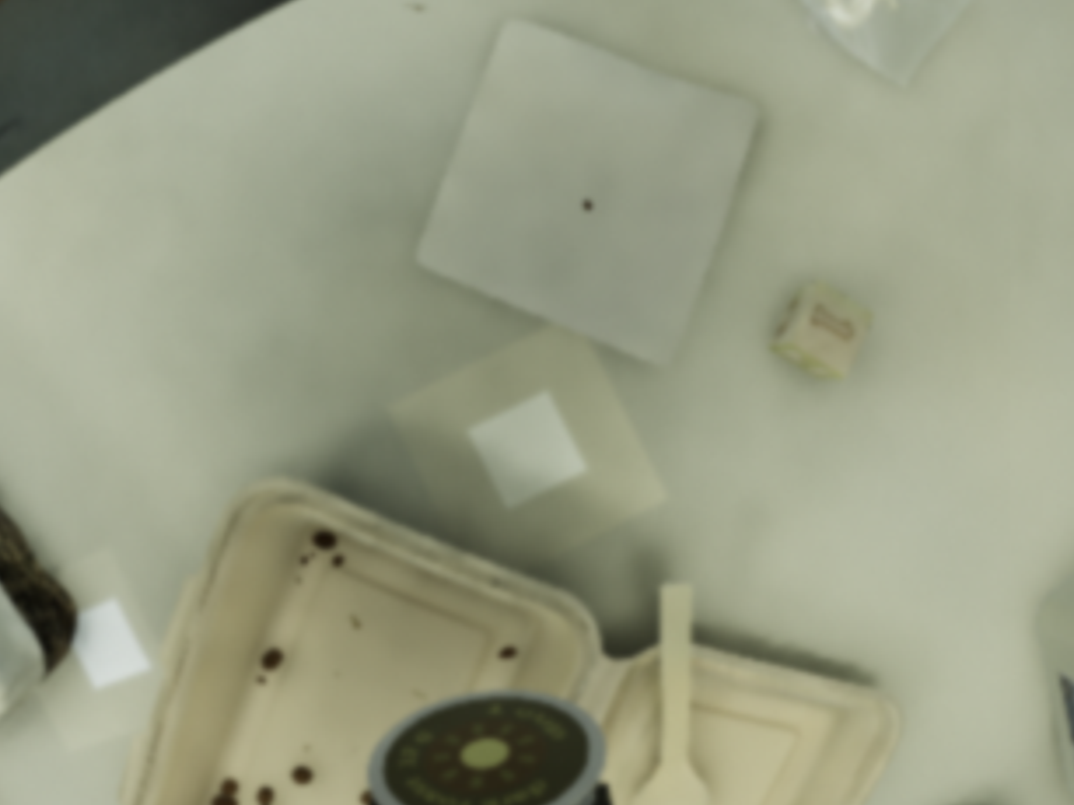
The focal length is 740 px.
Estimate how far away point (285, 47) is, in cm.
32.8
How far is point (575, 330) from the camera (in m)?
0.311
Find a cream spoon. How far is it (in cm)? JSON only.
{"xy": [669, 803], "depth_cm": 27.9}
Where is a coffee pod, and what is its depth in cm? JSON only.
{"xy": [474, 754], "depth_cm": 13.3}
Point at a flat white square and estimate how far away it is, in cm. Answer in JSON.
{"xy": [554, 229], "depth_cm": 31.6}
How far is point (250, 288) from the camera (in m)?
0.315
